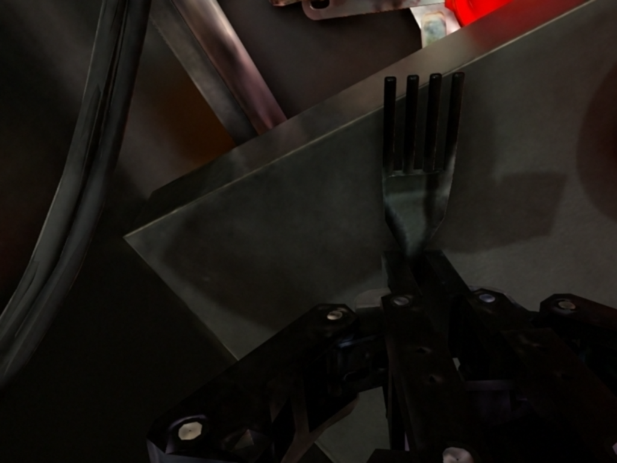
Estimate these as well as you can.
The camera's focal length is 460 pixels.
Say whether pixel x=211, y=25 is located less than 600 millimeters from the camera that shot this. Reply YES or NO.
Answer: YES.
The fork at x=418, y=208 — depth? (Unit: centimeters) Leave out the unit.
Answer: 15.2
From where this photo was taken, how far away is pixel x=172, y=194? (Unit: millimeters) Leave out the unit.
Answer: 200
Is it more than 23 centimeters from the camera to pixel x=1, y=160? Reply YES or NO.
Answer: NO.
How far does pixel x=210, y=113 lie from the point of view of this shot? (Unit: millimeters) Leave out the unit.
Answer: 335
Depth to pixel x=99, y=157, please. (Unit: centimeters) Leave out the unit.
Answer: 10.3
